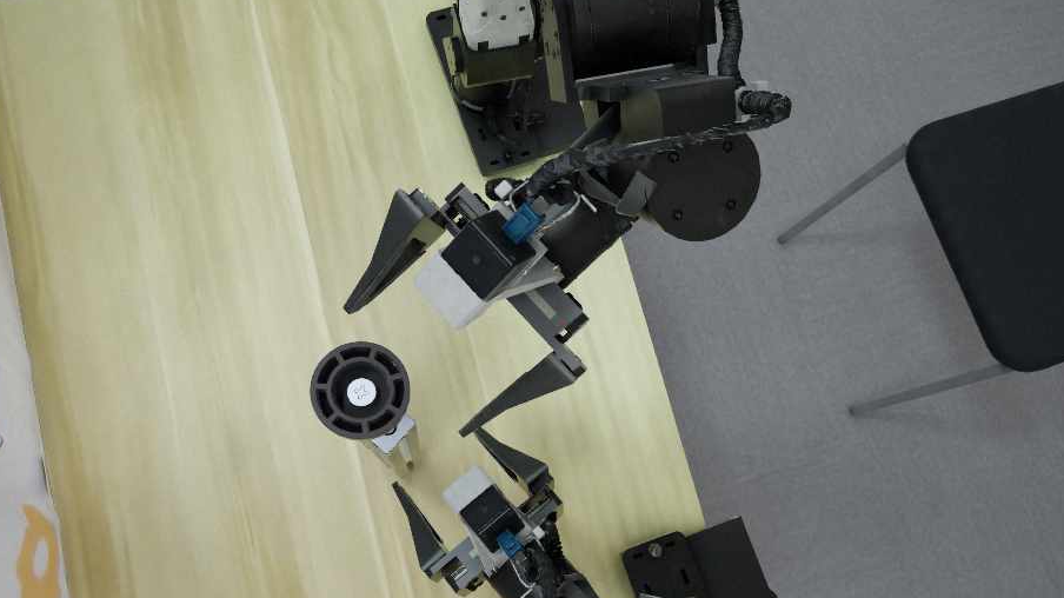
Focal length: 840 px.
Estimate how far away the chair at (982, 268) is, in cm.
129.7
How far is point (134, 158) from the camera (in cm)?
89.8
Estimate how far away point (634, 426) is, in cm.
89.6
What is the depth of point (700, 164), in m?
0.382
